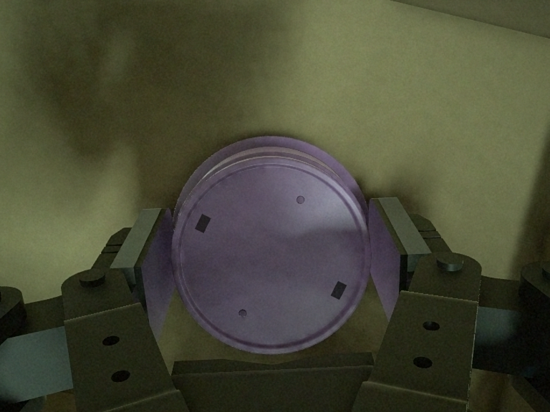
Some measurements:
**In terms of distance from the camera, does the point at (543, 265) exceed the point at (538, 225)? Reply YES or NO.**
NO

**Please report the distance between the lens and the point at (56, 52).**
16.8 centimetres

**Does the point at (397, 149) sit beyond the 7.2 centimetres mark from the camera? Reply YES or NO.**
YES

